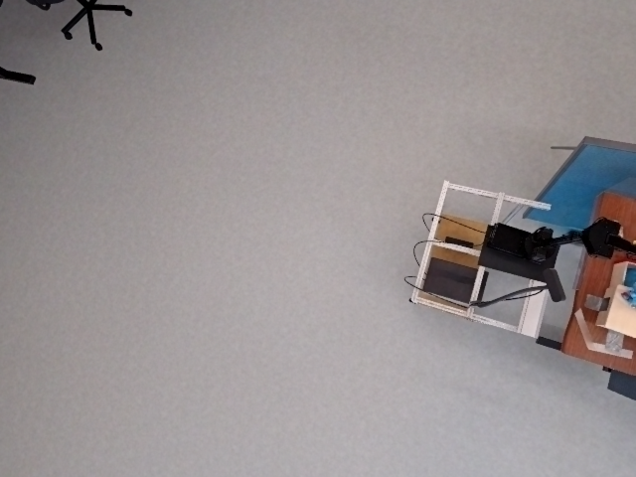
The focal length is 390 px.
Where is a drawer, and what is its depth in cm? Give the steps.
Location: (622, 269)
Edges: (609, 286), (630, 258)
Span in pixels = √((630 - 609)² + (286 - 258)²) = 35 px
Physical span ≈ 12.4 cm
Depth = focal length · physical span / span in pixels = 390 · 12.4 / 35 = 138.2 cm
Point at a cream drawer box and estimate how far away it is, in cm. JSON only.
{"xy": [616, 315], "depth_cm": 126.0}
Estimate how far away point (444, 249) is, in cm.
205.6
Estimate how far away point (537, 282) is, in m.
1.421
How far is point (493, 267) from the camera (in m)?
1.465
